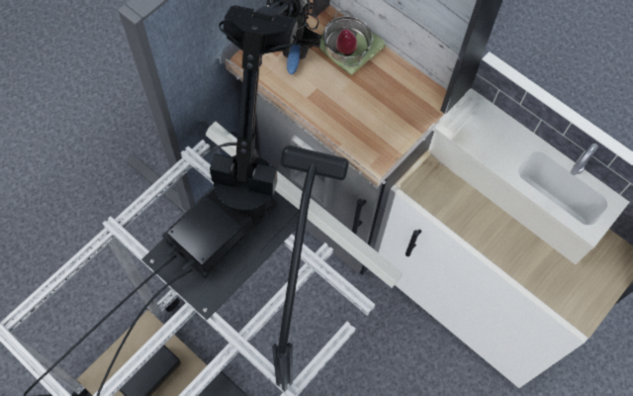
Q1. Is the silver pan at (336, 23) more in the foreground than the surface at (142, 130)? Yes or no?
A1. yes

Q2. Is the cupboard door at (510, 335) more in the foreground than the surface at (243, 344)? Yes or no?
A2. no

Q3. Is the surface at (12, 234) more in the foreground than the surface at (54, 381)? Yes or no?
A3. no

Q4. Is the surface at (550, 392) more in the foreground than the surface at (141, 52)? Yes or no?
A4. no

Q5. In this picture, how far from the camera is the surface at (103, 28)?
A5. roughly 2.26 metres

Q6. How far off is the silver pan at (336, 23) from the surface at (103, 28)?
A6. roughly 1.02 metres

